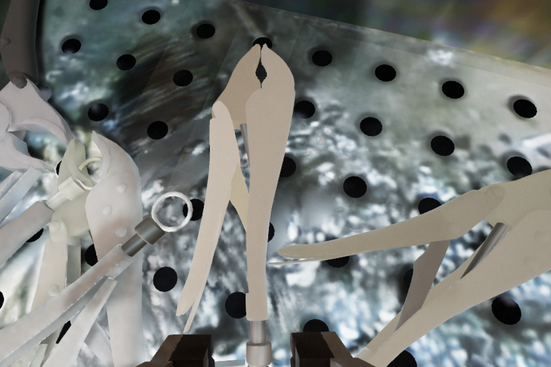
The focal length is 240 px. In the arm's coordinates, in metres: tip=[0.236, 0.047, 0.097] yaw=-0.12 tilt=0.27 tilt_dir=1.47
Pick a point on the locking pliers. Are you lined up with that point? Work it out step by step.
Locking pliers: pixel (265, 127)
Spot straight below the gripper: (254, 322)
Gap right in the picture ≈ 0.011 m
Gap up in the picture ≈ 0.125 m
Picture right, in the arm's axes = (cos(yaw), sin(yaw)) = (cos(-0.12), sin(-0.12)) = (0.993, -0.120)
Picture up, in the arm's axes = (-sin(yaw), cos(yaw)) = (0.120, 0.993)
Move = gap right × picture right + gap up × picture up = 0.011 × (0.993, -0.120) + 0.125 × (0.120, 0.993) = (0.026, 0.123) m
Goal = tip + move = (0.236, 0.047) + (0.026, 0.123) = (0.262, 0.170) m
Distance to move = √(0.026² + 0.123²) = 0.126 m
Lined up (within 0.02 m)? 0.126 ≥ 0.02, so no
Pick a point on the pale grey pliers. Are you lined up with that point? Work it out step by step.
Pale grey pliers: pixel (8, 119)
Spot straight below the gripper: (254, 322)
Gap right in the picture ≈ -0.172 m
Gap up in the picture ≈ 0.139 m
Picture right, in the arm's axes = (cos(yaw), sin(yaw)) = (cos(-0.12), sin(-0.12)) = (0.993, -0.120)
Picture up, in the arm's axes = (-sin(yaw), cos(yaw)) = (0.120, 0.993)
Move = gap right × picture right + gap up × picture up = -0.172 × (0.993, -0.120) + 0.139 × (0.120, 0.993) = (-0.154, 0.159) m
Goal = tip + move = (0.236, 0.047) + (-0.154, 0.159) = (0.082, 0.206) m
Distance to move = √((-0.154)² + 0.159²) = 0.221 m
Lined up (within 0.02 m)? 0.221 ≥ 0.02, so no
